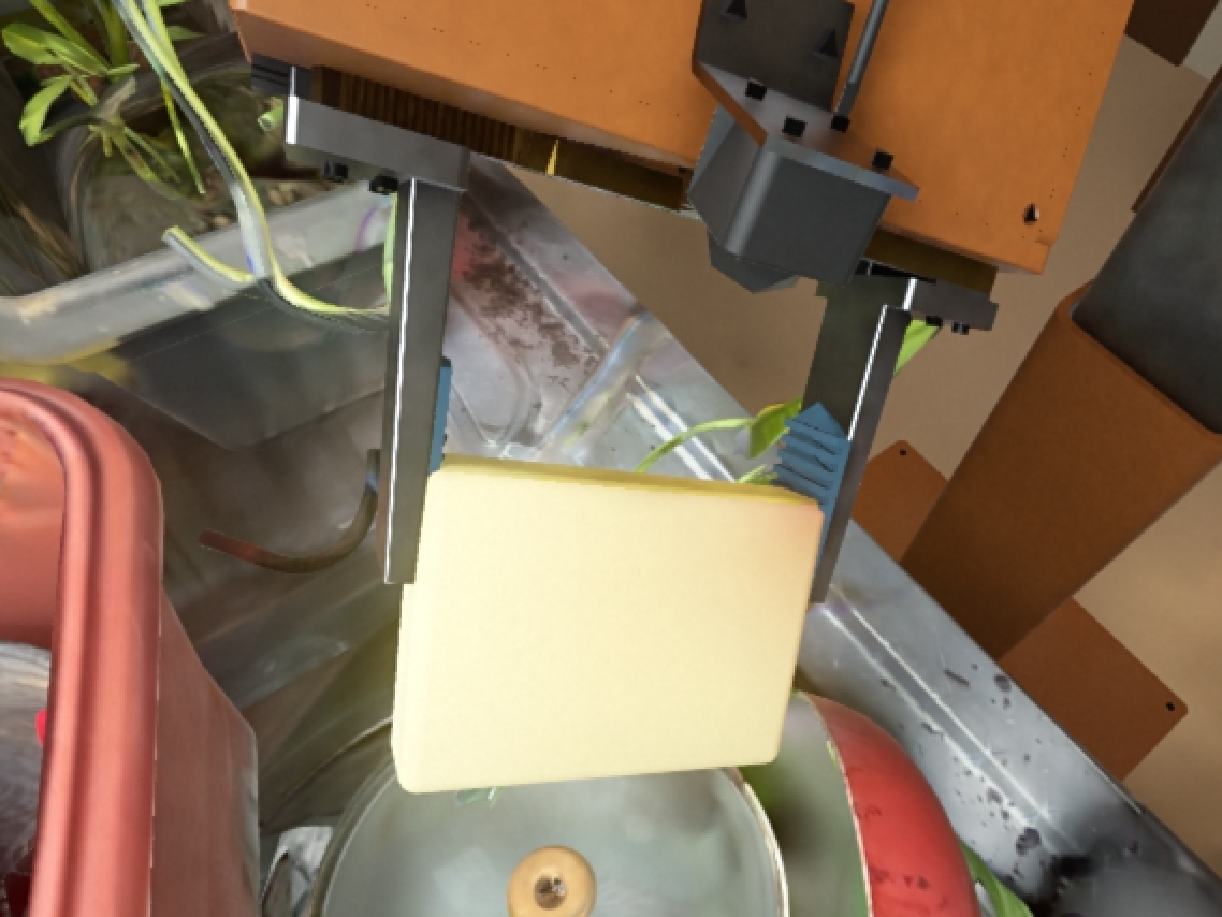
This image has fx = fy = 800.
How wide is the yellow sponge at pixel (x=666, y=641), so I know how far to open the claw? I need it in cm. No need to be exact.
9
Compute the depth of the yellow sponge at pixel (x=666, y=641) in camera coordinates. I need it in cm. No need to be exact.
18
